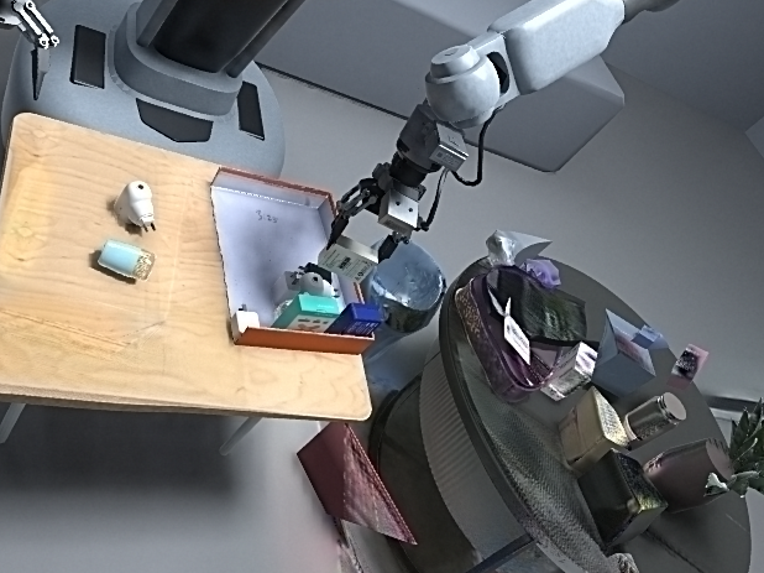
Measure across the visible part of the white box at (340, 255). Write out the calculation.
True size ≈ 7.6 cm
Opposite edges: (323, 247), (371, 269)
Apparent size = sqrt((371 - 323)^2 + (269 - 247)^2) = 53 px
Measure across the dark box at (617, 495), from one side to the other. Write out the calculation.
True size ≈ 10.3 cm
Opposite edges: (592, 514), (646, 476)
Apparent size = sqrt((646 - 592)^2 + (514 - 476)^2) = 66 px
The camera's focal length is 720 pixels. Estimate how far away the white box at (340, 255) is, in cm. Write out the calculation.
Depth = focal length * true size / apparent size = 720 * 7.6 / 53 = 103.2 cm
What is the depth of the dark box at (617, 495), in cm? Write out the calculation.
Depth = focal length * true size / apparent size = 720 * 10.3 / 66 = 112.4 cm
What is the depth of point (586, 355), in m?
1.23
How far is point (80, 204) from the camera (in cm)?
104.4
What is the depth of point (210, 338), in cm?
102.0
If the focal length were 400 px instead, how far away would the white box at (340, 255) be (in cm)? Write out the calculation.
Depth = focal length * true size / apparent size = 400 * 7.6 / 53 = 57.4 cm
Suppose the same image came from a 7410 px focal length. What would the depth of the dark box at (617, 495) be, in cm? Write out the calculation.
Depth = focal length * true size / apparent size = 7410 * 10.3 / 66 = 1156.4 cm
